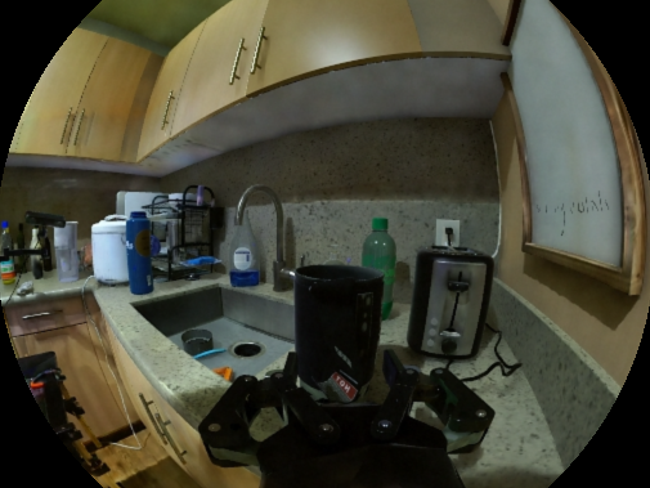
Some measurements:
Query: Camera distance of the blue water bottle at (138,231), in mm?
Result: 562 mm
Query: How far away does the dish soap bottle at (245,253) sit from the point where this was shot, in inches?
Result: 31.9 in
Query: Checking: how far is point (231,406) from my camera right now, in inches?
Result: 3.5 in
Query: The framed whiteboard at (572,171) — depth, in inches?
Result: 6.3 in
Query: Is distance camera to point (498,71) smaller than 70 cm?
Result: yes
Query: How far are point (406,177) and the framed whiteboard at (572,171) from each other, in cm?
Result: 49.8 cm
